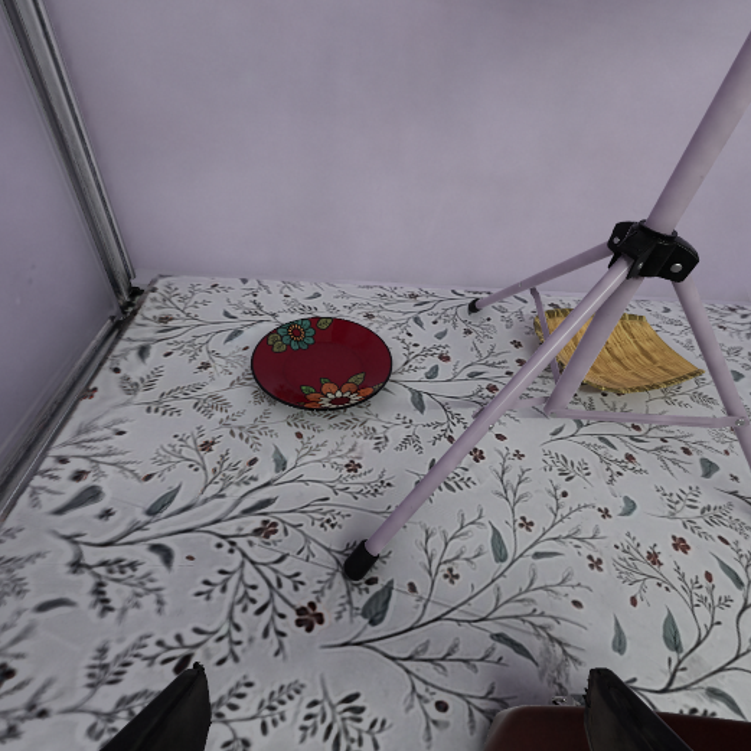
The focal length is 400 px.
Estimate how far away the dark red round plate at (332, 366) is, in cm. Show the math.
True size ~ 15.6 cm
Opposite edges: (250, 364), (393, 364)
Size in pixels = 393 - 250 = 143 px
Distance from the camera = focal length * true size / size in pixels = 400 * 15.6 / 143 = 43.6 cm
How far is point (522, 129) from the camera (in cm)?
53.1
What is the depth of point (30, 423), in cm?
40.7
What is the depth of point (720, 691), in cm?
28.5
